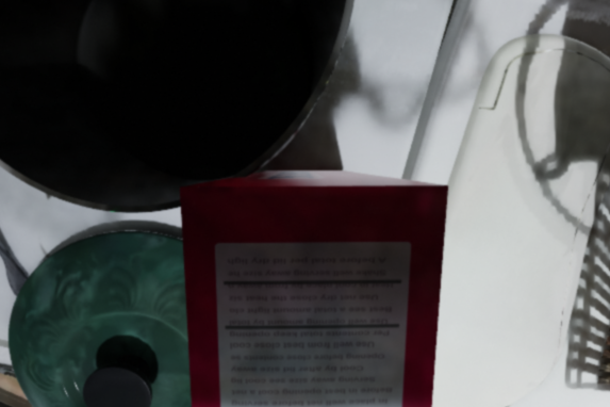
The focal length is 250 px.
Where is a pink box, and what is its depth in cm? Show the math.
Pixel: (282, 257)
Edges: (188, 351), (435, 351)
Span in the image = 435 − 188 = 247 px
Physical span ≈ 6.4 cm
Distance from the camera = focal length × physical span / span in the image = 250 × 6.4 / 247 = 6.5 cm
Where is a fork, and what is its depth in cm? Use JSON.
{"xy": [11, 266], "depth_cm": 21.5}
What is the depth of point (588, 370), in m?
0.22
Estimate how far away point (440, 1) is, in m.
0.19
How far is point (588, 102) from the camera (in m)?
0.18
